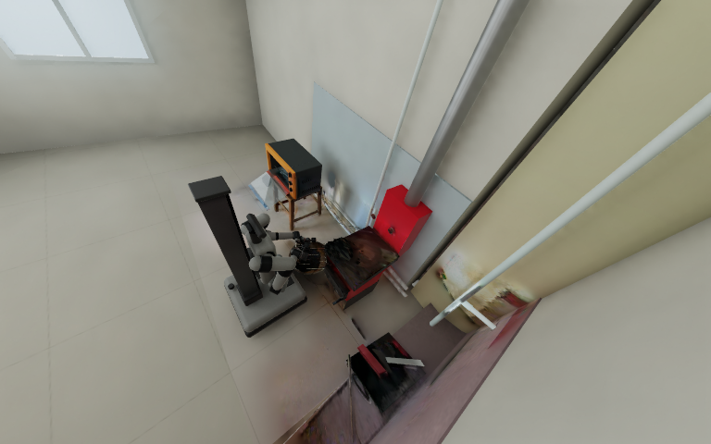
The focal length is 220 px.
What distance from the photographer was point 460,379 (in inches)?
41.37

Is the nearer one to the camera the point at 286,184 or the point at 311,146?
the point at 286,184

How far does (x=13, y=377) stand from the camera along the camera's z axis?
1.263 metres

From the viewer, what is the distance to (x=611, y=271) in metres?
0.888

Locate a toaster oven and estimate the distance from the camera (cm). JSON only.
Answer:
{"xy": [281, 173], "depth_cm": 211.4}

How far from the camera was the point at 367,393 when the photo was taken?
1381 mm

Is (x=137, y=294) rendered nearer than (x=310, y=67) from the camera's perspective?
Yes

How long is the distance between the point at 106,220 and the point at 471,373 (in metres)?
3.137

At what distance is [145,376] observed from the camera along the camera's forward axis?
4.491 feet

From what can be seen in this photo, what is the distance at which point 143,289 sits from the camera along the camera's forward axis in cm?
169.0

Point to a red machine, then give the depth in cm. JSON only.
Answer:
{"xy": [400, 227], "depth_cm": 151.2}

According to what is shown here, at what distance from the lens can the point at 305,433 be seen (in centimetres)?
122.2

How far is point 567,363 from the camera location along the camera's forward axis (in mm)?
618

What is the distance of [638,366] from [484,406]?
0.458 m

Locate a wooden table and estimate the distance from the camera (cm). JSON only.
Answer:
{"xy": [291, 199], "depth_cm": 199.8}

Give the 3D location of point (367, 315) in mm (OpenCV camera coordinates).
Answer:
(100, 814, 1868)

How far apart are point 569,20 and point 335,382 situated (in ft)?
7.065

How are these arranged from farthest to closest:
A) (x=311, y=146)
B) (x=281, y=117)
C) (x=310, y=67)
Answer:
(x=281, y=117), (x=311, y=146), (x=310, y=67)

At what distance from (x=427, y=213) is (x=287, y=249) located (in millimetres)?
1418

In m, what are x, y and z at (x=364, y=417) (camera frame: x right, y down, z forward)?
(0.054, 1.191, 1.311)
